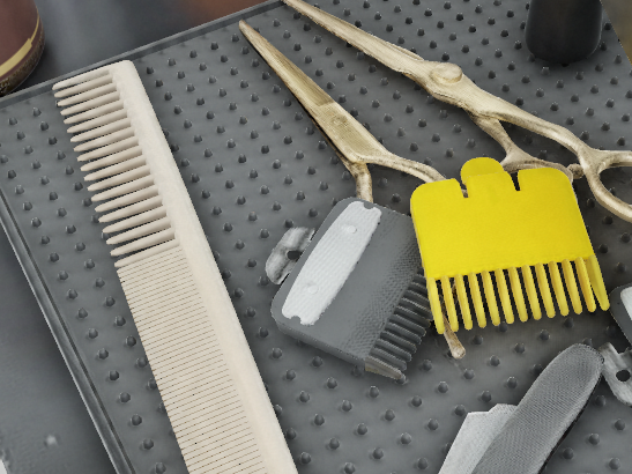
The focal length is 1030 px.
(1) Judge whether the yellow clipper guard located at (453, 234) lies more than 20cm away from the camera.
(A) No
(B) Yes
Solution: (B) Yes
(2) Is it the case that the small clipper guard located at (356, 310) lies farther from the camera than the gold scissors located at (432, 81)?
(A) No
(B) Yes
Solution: (A) No
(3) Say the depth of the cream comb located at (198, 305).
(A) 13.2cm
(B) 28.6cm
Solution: (B) 28.6cm
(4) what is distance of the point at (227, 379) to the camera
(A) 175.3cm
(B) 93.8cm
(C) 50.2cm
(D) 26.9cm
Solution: (D) 26.9cm
